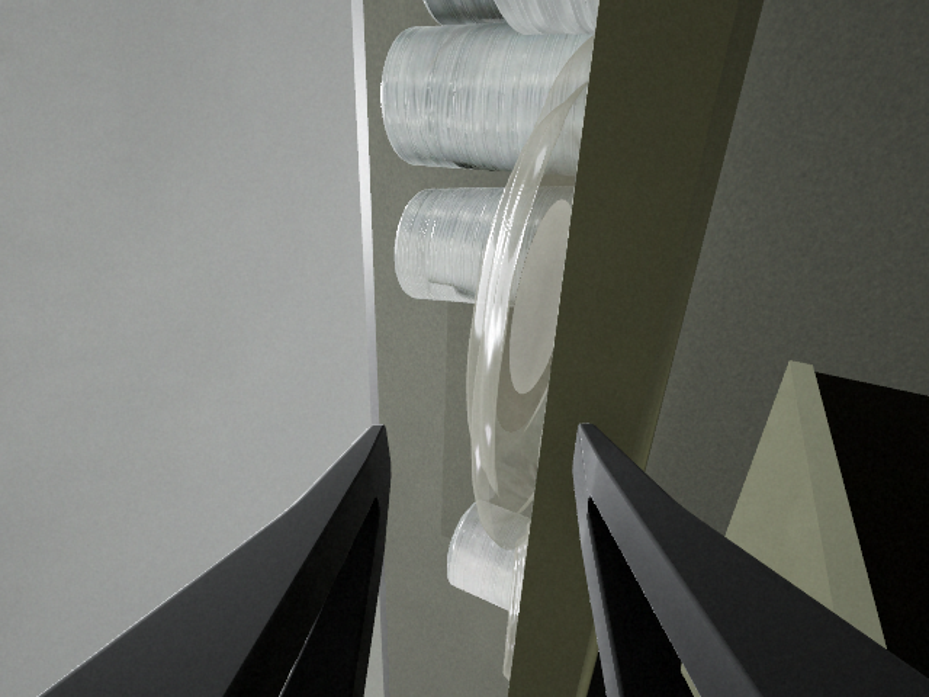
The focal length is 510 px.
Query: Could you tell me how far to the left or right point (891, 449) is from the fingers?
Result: right by 0.287 metres
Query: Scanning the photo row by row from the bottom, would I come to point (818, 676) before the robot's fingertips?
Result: yes
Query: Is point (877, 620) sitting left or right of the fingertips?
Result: right
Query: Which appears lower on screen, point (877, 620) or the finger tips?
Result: point (877, 620)
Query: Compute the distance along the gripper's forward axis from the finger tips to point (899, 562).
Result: 0.080 metres
